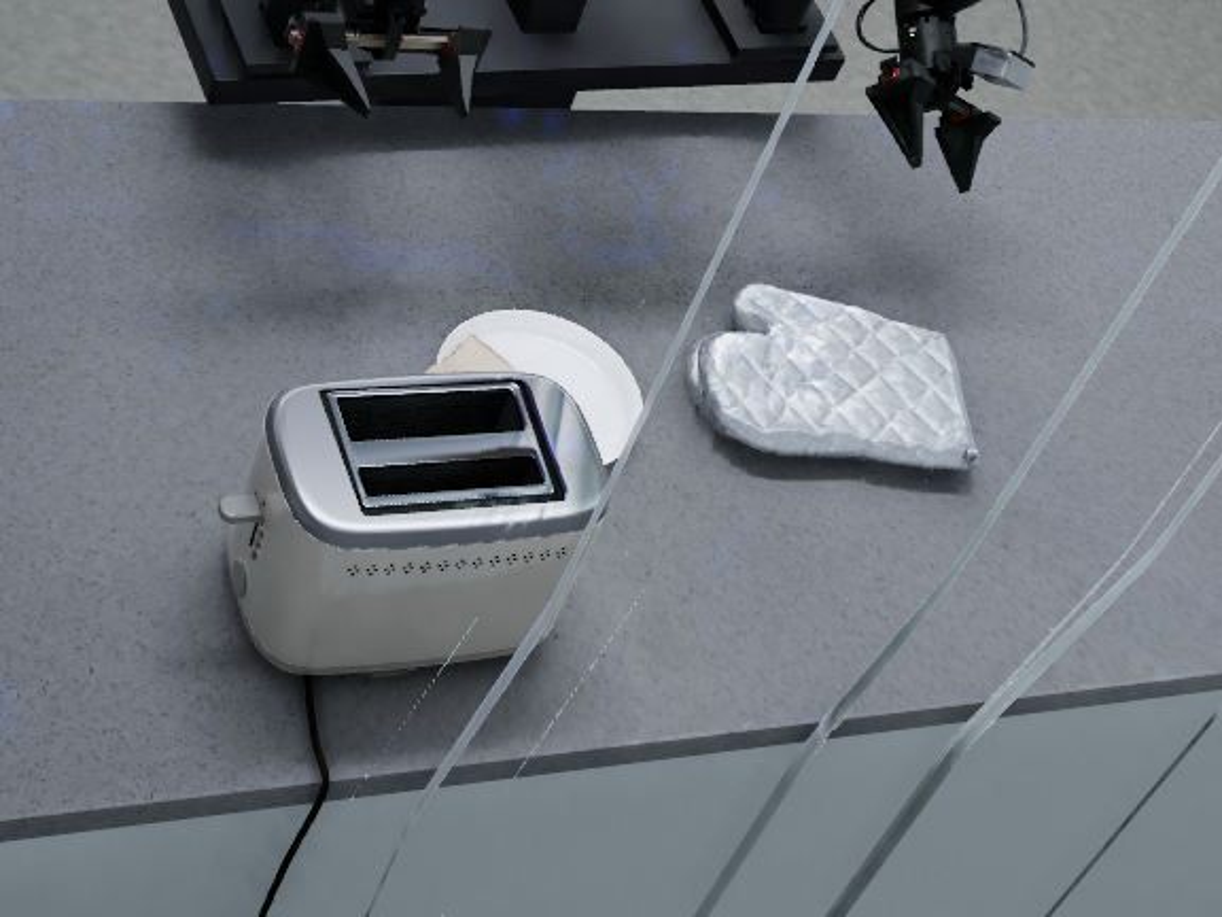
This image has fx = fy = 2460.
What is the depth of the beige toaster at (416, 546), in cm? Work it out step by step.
True size ≈ 23.1 cm
Edge pixels: (406, 373), (424, 666)
Size in pixels = √((424 - 406)² + (666 - 373)²) = 294 px
Distance from the camera = focal length · true size / size in pixels = 2460 · 23.1 / 294 = 193.3 cm
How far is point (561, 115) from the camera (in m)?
2.442
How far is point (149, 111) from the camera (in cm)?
224.0
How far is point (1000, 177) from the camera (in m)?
2.636
